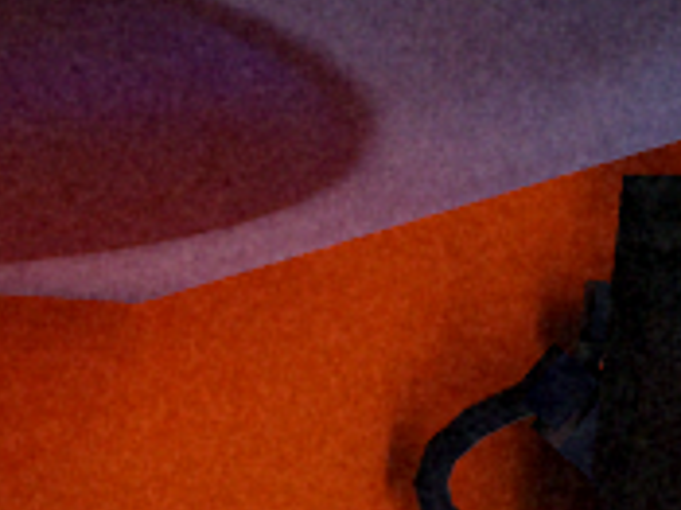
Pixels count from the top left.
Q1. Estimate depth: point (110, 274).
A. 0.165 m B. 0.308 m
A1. A

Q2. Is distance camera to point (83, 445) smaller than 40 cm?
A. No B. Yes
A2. B

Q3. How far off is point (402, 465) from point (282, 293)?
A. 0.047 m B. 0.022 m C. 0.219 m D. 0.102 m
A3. B

